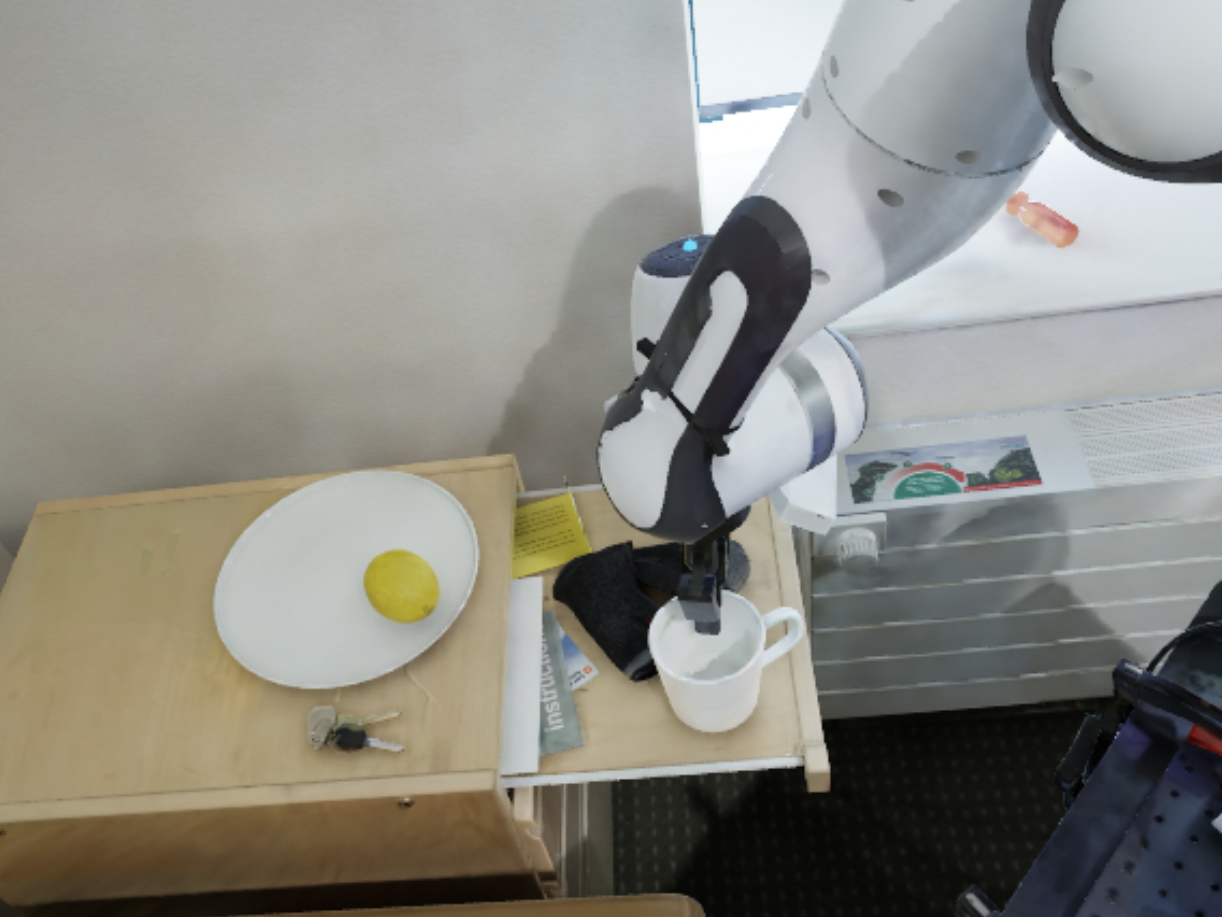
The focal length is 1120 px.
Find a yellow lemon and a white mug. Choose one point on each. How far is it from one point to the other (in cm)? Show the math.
Yellow lemon: at (411, 588), depth: about 101.7 cm
White mug: at (711, 702), depth: about 92.6 cm
Gap in the image plane: about 27.6 cm
Depth gap = 101.7 - 92.6 = 9.1 cm
Distance = sqrt(gap in the image plane^2 + depth gap^2) = sqrt(27.6^2 + 9.1^2) = 29.1 cm
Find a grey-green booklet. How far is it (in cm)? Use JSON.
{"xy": [566, 728], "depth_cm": 100.5}
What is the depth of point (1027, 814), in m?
1.604
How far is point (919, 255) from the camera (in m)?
0.519
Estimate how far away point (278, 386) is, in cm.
125.7
